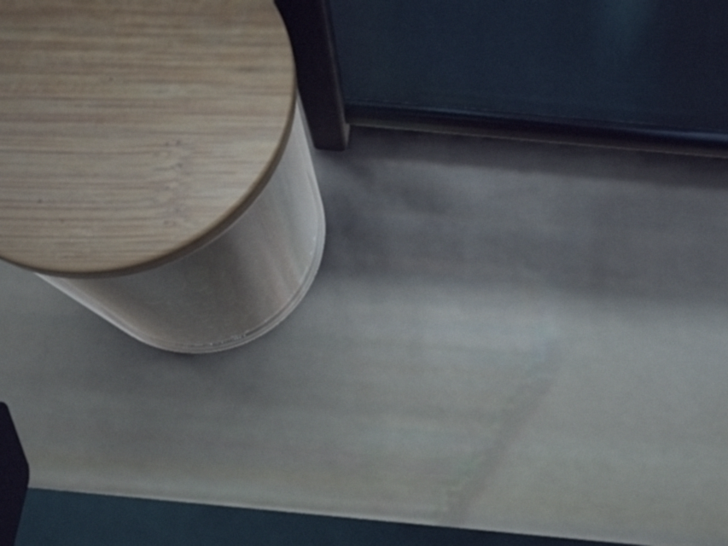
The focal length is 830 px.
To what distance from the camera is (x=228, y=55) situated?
147 mm

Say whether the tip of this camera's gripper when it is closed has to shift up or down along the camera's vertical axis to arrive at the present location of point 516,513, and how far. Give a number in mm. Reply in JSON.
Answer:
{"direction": "down", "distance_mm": 38}

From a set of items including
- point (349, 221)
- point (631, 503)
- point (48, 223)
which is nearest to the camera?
point (48, 223)

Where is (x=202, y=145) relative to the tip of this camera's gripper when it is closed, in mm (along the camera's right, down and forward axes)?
(-31, -43, 30)

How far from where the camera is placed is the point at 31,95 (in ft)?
0.481

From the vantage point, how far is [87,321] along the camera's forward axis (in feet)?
0.733

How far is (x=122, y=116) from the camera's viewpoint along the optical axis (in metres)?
0.145

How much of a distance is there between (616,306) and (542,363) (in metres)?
0.025

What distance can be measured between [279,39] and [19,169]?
0.163 feet

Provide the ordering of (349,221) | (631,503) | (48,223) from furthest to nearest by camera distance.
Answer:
(349,221) → (631,503) → (48,223)

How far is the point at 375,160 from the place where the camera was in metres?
0.233

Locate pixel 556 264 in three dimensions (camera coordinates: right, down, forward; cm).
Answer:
(5.2, -0.2, 22.3)

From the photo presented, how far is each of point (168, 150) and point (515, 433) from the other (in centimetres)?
11.7

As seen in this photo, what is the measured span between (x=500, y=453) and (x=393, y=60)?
108mm

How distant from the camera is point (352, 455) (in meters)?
0.211

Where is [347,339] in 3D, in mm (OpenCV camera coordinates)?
(-4, 18, 219)

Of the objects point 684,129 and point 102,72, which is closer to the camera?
point 102,72

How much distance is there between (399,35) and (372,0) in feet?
0.044

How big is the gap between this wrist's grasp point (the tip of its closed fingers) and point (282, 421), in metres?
0.106

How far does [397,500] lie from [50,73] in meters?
0.126

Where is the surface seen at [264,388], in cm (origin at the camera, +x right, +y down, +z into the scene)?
(-2.6, 3.0, 21.7)

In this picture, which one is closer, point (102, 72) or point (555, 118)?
point (102, 72)

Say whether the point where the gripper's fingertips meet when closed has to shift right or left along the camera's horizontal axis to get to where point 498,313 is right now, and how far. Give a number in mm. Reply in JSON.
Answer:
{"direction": "right", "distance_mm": 32}

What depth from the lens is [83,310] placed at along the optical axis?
0.224m

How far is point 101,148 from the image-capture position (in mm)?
144

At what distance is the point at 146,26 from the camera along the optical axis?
0.150 meters
